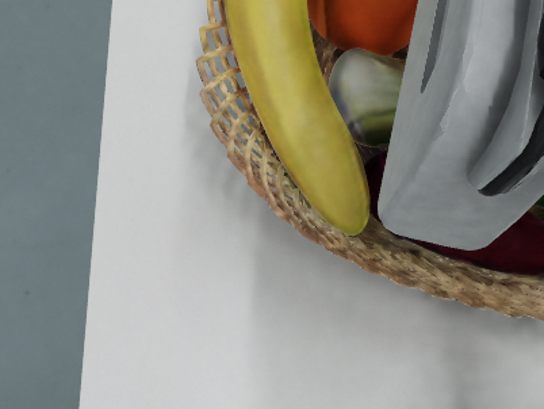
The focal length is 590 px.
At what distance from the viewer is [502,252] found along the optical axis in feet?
0.942

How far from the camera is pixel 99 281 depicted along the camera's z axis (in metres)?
0.332

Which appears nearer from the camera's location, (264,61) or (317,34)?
(264,61)

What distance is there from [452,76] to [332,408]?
0.722ft

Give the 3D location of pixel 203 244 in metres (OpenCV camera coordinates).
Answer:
(-0.039, 0.023, 0.336)

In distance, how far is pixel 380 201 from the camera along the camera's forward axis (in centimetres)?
18.8

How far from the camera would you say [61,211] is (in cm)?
113.7

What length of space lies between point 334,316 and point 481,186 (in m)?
0.196

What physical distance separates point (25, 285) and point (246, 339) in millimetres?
899

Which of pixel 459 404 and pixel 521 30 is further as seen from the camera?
pixel 459 404

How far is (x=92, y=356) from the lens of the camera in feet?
1.048

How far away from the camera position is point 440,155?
0.145m

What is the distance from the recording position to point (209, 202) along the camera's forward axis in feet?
1.128

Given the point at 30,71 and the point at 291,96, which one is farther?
the point at 30,71

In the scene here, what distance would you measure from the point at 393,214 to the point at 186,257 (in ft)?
0.600

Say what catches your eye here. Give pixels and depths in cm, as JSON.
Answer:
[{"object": "tan wicker basket", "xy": [445, 281], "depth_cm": 29.3}, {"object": "yellow banana", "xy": [291, 125], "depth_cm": 28.6}]

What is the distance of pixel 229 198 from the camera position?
0.344 meters

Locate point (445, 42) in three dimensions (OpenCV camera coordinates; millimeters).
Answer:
(43, -39, 149)
